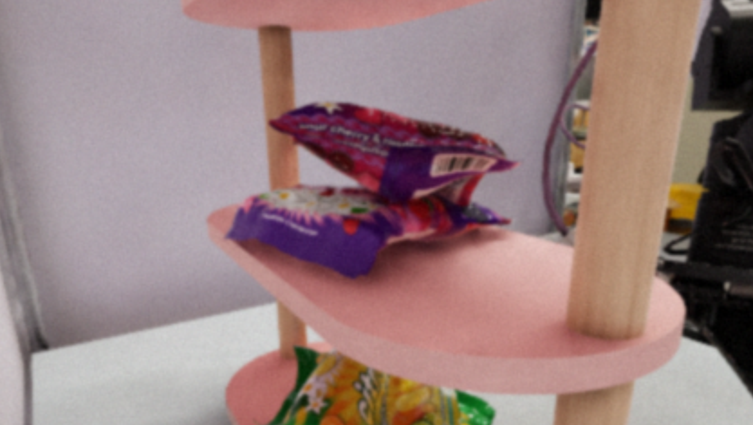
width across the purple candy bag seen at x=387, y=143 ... 4.4 cm
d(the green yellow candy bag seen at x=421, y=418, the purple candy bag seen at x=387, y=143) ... 18.7 cm
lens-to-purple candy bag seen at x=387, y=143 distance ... 27.4 cm
